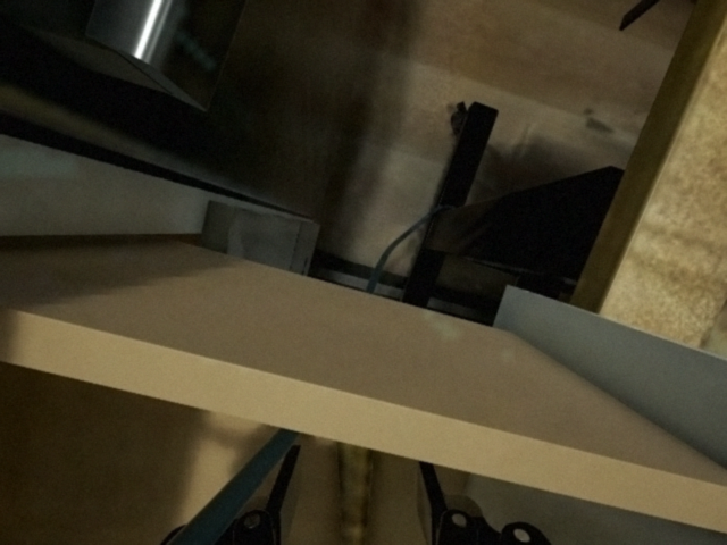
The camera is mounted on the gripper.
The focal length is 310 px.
Input: I want to know how far the dark teal cable @ 199,534 is from the camera. [cm]
Output: 7.6 centimetres.
Input: From this vantage point, how far off is pixel 283,139 (cm)?
Output: 29.5 centimetres.
Input: So how far is pixel 108,183 from the dark teal cable @ 199,534 (cm)?
Output: 12.9 centimetres.
Input: From the viewpoint of this shot, is pixel 460,199 under 35 centimetres away?
Output: No.
Input: In this picture, how far from the camera is pixel 152,343 (cm)?
Output: 6.5 centimetres.
Input: Taking 17 centimetres as the threshold, is pixel 326,67 beyond it from the camera?
Output: Yes.
